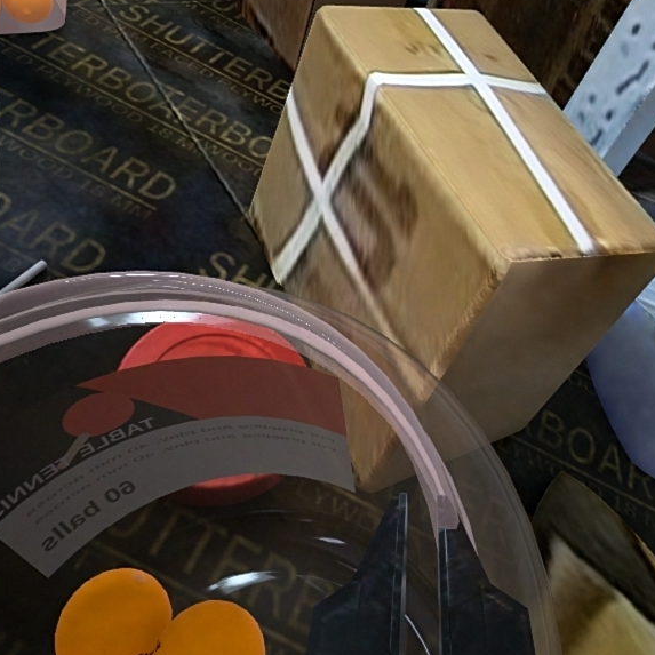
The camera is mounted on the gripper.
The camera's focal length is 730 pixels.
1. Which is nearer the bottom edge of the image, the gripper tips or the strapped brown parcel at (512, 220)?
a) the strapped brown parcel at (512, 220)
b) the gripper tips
b
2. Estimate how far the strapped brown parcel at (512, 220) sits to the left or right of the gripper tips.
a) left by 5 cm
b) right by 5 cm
b
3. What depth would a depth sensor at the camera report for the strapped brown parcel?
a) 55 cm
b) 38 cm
b
